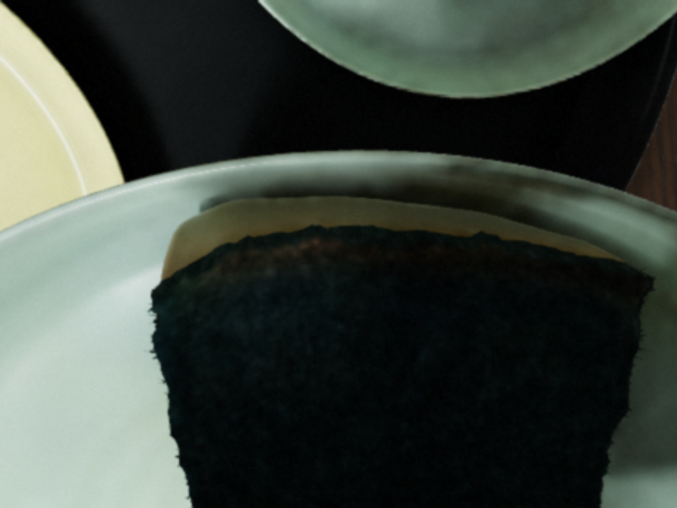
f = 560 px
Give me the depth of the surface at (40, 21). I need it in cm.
About 17.1cm
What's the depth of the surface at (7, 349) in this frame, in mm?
About 92mm
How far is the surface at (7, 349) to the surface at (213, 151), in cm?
About 11.6cm
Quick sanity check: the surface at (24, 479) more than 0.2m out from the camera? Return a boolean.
False
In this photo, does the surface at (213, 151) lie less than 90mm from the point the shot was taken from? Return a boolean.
False
